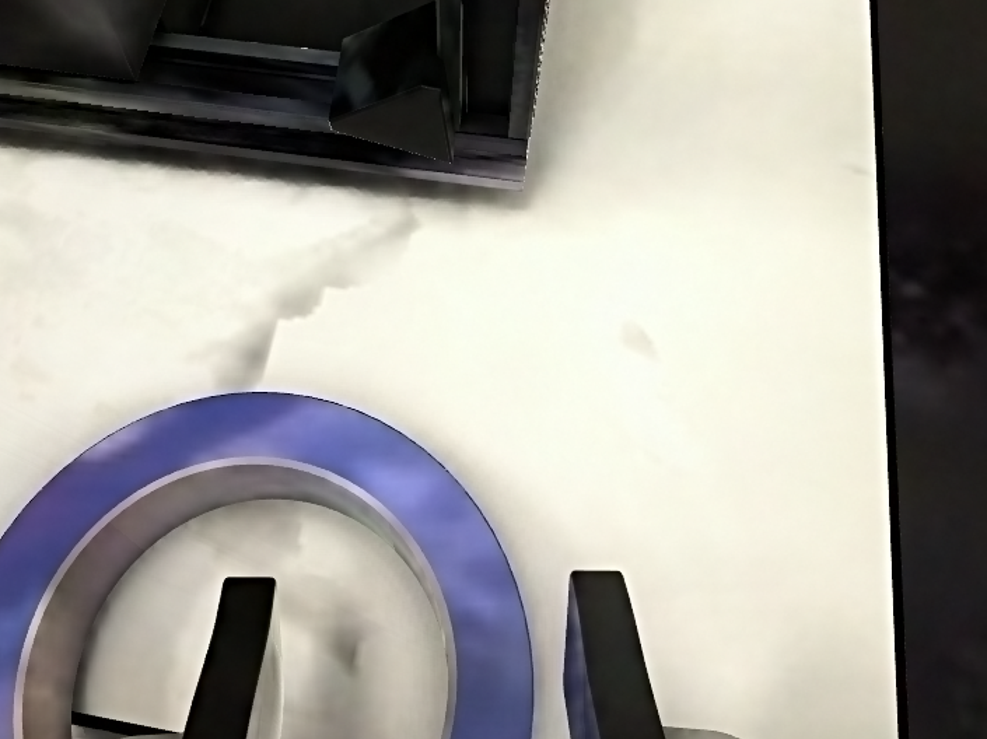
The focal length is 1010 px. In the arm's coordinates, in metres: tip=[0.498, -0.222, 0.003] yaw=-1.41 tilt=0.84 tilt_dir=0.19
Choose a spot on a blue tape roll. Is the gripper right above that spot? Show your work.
Blue tape roll: at (193, 451)
Where the gripper would land: (431, 674)
Offset right in the picture ≈ -0.045 m
Offset up in the picture ≈ 0.037 m
Picture right, in the arm's axes = (cos(yaw), sin(yaw)) = (cos(-1.41), sin(-1.41)) = (0.160, -0.987)
Picture up, in the arm's axes = (-sin(yaw), cos(yaw)) = (0.987, 0.160)
Move = offset right × picture right + offset up × picture up = -0.045 × (0.160, -0.987) + 0.037 × (0.987, 0.160) = (0.029, 0.050) m
Target = tip + move = (0.498, -0.222) + (0.029, 0.050) = (0.527, -0.172) m
Length of the move = √(0.029² + 0.050²) = 0.058 m
Lined up (within 0.02 m)? 0.058 ≥ 0.02, so no
